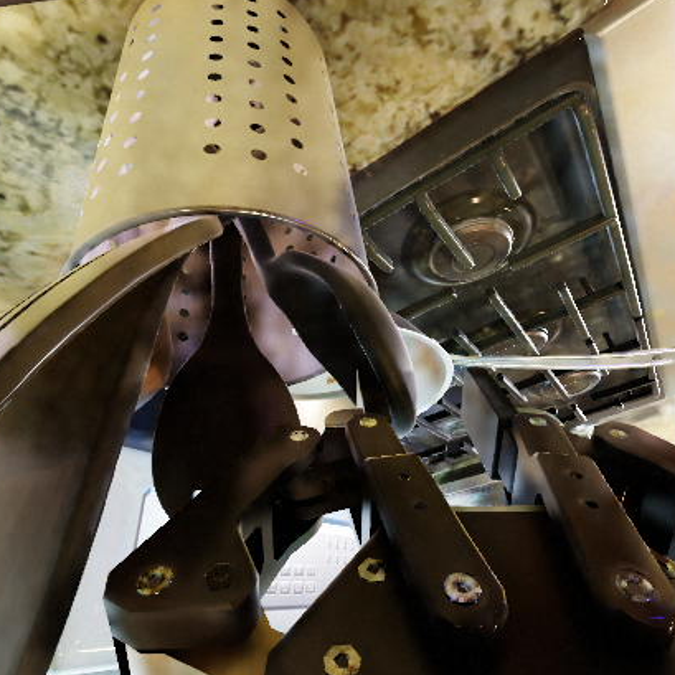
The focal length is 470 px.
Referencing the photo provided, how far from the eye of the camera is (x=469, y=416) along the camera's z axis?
0.159 m

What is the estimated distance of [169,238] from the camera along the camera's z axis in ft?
0.352

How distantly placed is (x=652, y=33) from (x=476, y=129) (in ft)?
0.360

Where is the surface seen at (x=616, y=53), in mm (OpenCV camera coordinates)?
(171, -174, 280)

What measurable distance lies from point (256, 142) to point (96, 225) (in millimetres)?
59

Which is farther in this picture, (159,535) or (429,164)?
(429,164)

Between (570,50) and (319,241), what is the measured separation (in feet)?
0.642

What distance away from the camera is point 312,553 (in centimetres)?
60.0

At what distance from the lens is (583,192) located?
415 mm

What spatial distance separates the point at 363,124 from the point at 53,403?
27.0 cm

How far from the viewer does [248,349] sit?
9.20 inches

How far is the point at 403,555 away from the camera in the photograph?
0.076 meters

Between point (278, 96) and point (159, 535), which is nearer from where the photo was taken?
point (159, 535)

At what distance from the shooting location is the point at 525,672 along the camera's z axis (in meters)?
0.062

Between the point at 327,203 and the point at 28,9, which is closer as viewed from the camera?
the point at 327,203

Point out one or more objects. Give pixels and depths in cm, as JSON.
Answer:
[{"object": "silver frying pan", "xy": [429, 357], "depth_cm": 49.2}, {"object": "dark spoon", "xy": [309, 304], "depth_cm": 20.4}]

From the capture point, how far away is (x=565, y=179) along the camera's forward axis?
0.405 m

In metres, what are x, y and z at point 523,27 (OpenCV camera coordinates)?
(0.112, -0.186, 0.275)
